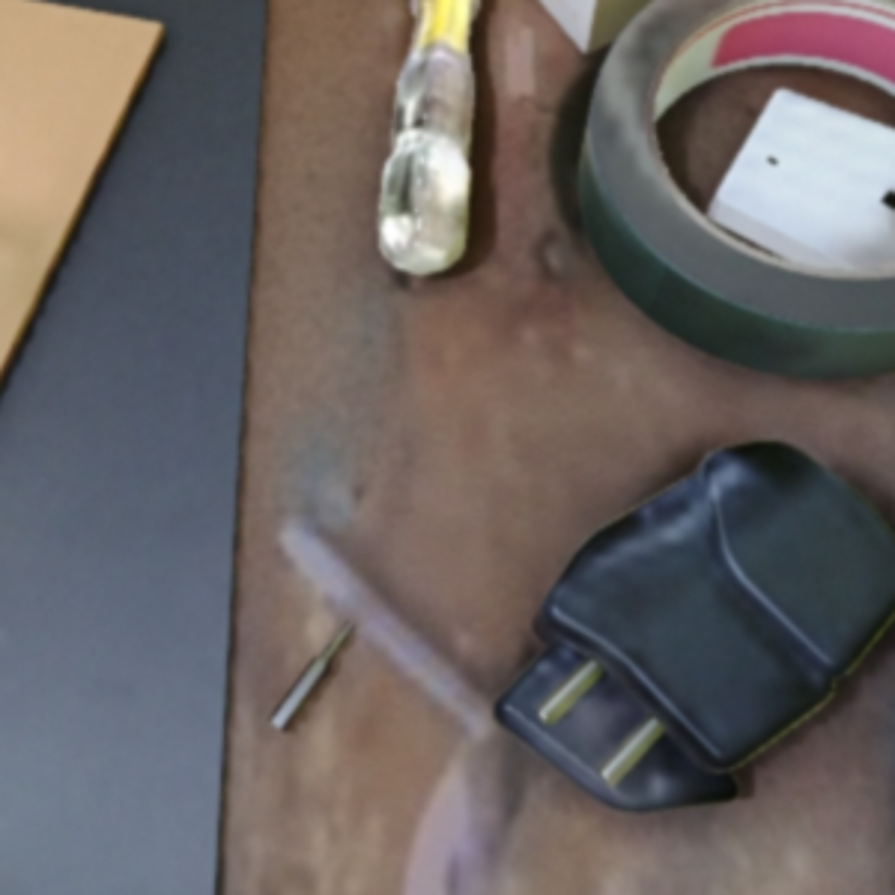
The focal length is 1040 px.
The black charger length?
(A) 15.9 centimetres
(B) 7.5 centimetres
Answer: (B) 7.5 centimetres
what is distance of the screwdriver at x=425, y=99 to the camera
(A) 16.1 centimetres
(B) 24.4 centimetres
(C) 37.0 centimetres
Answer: (B) 24.4 centimetres
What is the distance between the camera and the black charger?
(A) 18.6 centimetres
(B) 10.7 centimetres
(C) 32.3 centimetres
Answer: (A) 18.6 centimetres
